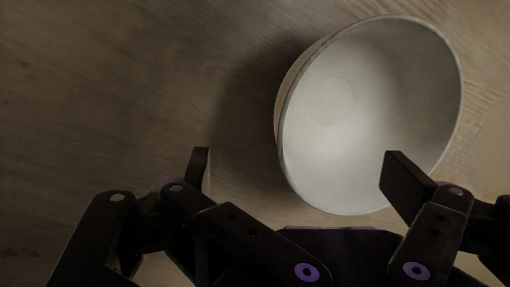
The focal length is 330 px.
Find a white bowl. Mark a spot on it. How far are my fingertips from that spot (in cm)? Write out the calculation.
Where the fingertips would meet: pixel (293, 156), depth ≈ 17.5 cm
White bowl: pixel (411, 100), depth ≈ 28.2 cm
Forward = object depth - fingertip depth = 28.2 - 17.5 = 10.7 cm
Right of the fingertips ≈ 11.4 cm
Down from the fingertips ≈ -4.4 cm
Distance = sqrt(forward^2 + right^2 + down^2) = sqrt(10.7^2 + 11.4^2 + (-4.4)^2) = 16.2 cm
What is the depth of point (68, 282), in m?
0.074
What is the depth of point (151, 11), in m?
0.232
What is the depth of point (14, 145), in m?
0.239
